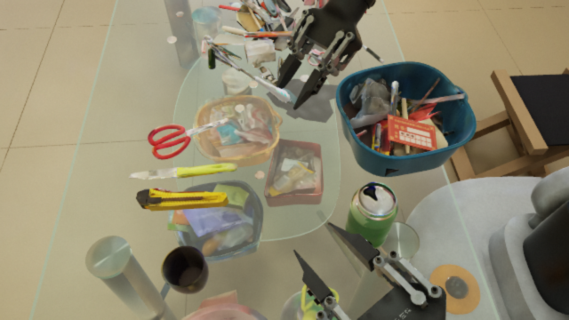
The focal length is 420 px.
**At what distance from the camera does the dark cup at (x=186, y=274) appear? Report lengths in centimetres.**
It's about 63.2 cm away.

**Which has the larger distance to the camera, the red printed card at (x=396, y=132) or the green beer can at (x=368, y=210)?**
Probably the red printed card.

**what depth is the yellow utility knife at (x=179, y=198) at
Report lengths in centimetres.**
I'd say 69.8 cm.

